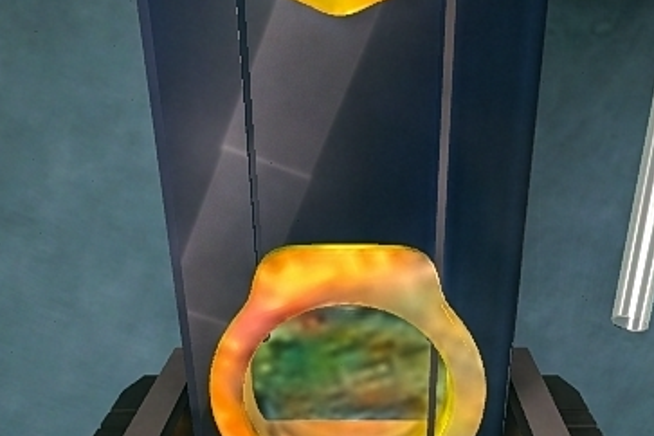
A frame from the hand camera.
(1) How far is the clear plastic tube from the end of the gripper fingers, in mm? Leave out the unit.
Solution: 114
